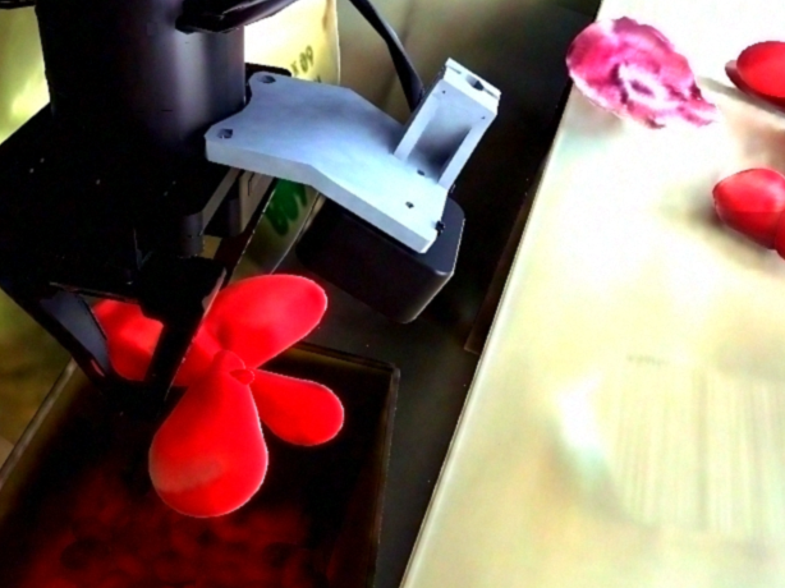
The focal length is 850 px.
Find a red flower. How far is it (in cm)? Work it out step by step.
Pixel: (780, 226)
Edges: (775, 250), (777, 172)
Size in pixels = sqrt((777 - 775)^2 + (250 - 172)^2) = 78 px
Actual size ≈ 6.9 cm
Distance from the camera = focal length * actual size / size in pixels = 850 * 6.9 / 78 = 75.2 cm
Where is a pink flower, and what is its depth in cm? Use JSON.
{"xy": [662, 78], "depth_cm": 80.1}
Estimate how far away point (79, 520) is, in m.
0.98
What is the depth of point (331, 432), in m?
0.30
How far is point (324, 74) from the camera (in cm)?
127.8
